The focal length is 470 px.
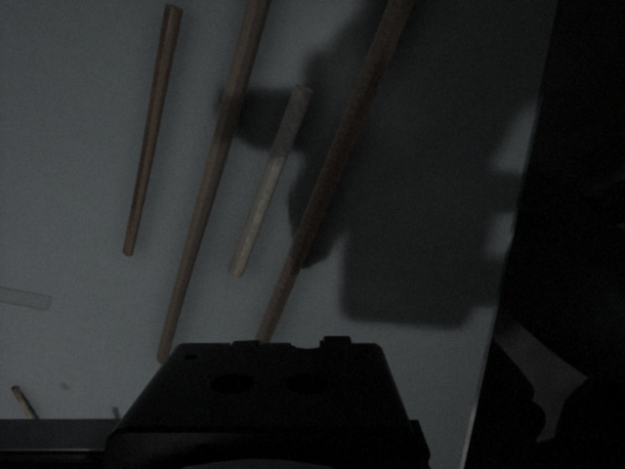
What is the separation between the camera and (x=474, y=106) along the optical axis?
0.497ft

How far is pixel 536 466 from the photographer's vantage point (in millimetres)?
406

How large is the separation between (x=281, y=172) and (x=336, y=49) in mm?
46

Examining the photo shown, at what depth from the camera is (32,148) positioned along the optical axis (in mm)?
180

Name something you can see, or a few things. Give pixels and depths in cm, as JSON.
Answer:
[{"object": "thick brown stick", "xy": [347, 129], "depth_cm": 15.5}, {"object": "thin stick", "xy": [264, 188], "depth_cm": 16.9}]

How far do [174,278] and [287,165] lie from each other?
7.5 cm

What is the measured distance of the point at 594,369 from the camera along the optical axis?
0.951 ft

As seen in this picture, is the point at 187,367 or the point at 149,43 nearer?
the point at 187,367

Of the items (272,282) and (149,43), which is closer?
(149,43)

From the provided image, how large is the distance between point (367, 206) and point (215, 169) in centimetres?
5.7

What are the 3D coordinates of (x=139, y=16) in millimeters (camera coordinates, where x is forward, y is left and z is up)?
(151, 56, 71)

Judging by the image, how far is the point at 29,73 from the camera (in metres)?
0.17

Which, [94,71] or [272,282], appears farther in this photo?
[272,282]

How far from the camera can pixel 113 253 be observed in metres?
0.20

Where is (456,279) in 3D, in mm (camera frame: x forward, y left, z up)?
(185, -57, -18)

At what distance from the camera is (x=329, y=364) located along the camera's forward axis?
69 millimetres

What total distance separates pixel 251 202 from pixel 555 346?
0.797ft

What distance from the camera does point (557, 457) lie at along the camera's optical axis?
0.35m
